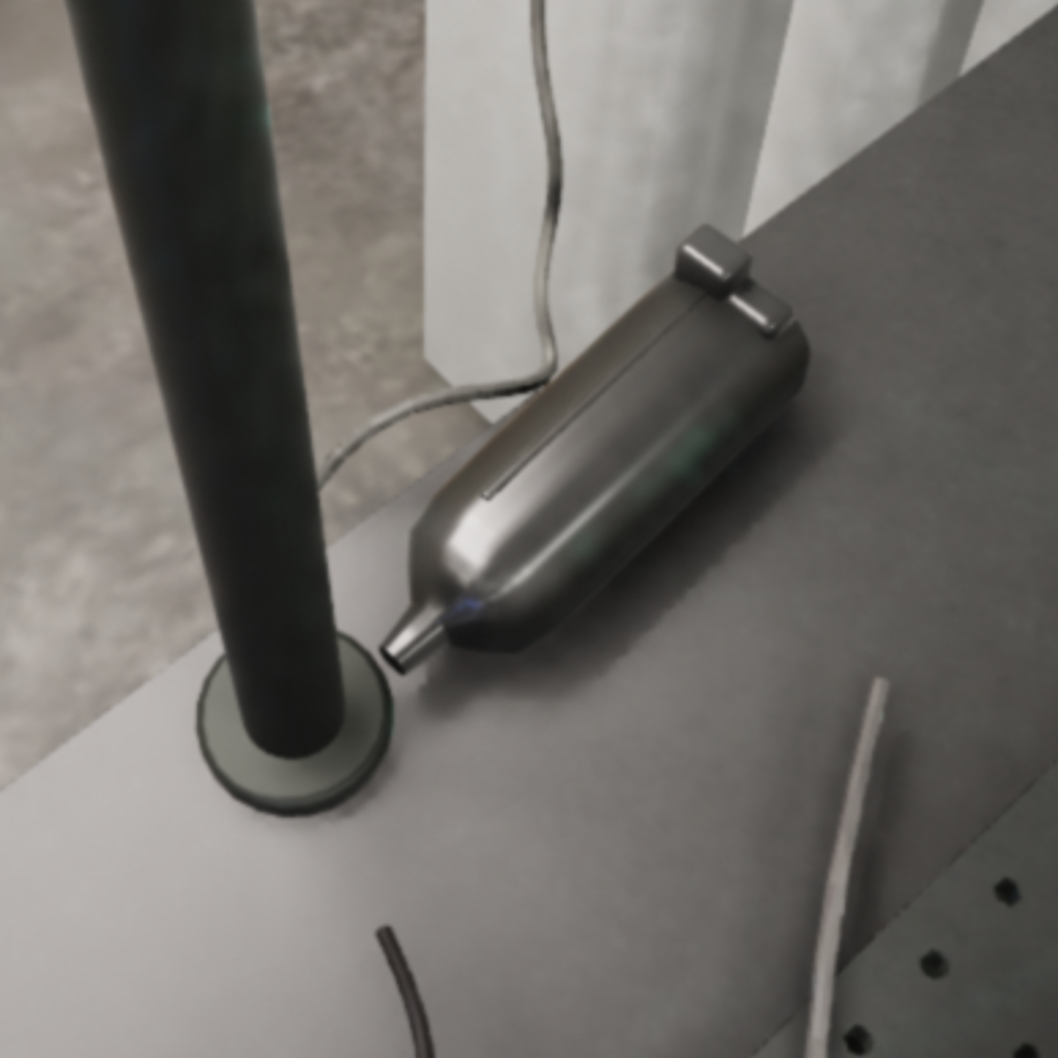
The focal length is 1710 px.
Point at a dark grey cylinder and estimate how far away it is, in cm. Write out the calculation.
Location: (668, 422)
Edge pixels: (395, 669), (767, 289)
Size in pixels = √((767 - 395)² + (669 - 289)²) = 532 px
Physical size ≈ 14.2 cm
Distance from the camera = focal length · physical size / size in pixels = 1710 · 14.2 / 532 = 45.6 cm
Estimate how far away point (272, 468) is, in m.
0.33
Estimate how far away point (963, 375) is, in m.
0.50
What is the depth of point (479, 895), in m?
0.42
